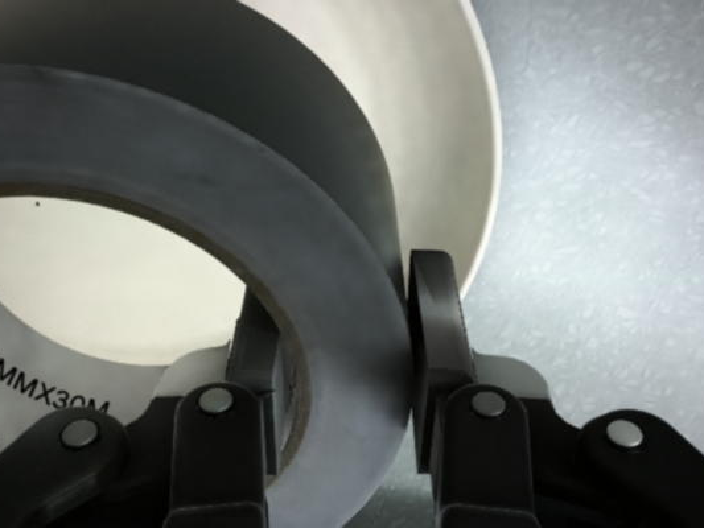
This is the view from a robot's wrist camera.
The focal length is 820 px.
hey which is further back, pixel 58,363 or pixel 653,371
pixel 653,371
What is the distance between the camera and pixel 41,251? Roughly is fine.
0.29m
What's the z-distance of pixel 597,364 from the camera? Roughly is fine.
0.35m
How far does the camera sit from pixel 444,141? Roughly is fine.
0.27m
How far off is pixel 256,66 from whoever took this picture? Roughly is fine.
0.13m
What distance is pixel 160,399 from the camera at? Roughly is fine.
0.13m
